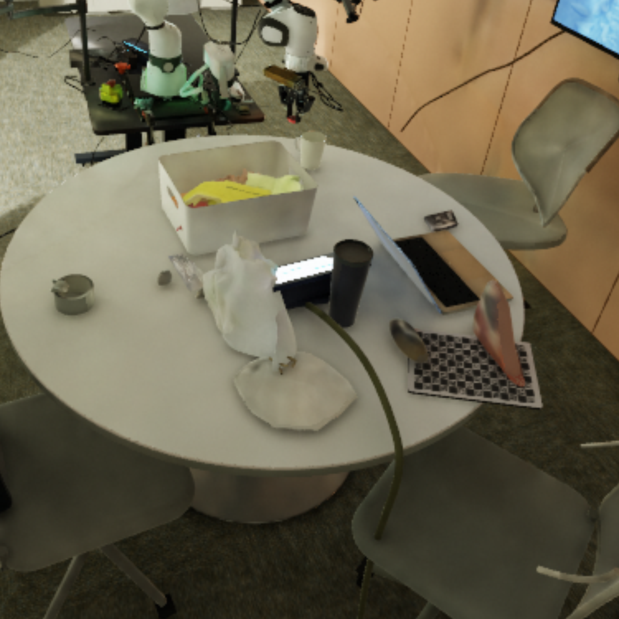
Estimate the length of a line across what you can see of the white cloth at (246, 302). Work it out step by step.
Actual size ≈ 16.8 cm
Edges: (213, 311), (280, 294)
Apparent size = √((280 − 213)² + (311 − 294)²) = 69 px
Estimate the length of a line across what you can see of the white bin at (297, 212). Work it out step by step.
Actual size ≈ 45.4 cm
Edges: (161, 207), (318, 186)
Apparent size = √((318 − 161)² + (207 − 186)²) = 158 px
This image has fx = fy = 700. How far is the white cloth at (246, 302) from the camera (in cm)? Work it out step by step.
Distance = focal length × actual size ÷ apparent size = 700 × 16.8 ÷ 69 = 170.4 cm
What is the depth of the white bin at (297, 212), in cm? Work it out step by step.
Distance = focal length × actual size ÷ apparent size = 700 × 45.4 ÷ 158 = 201.1 cm
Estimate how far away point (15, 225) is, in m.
3.174
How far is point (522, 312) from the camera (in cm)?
178.8
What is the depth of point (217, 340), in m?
1.634
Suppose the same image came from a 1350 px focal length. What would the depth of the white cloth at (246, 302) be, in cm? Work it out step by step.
Distance = focal length × actual size ÷ apparent size = 1350 × 16.8 ÷ 69 = 328.7 cm
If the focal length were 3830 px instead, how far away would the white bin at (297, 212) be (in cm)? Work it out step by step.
Distance = focal length × actual size ÷ apparent size = 3830 × 45.4 ÷ 158 = 1100.5 cm
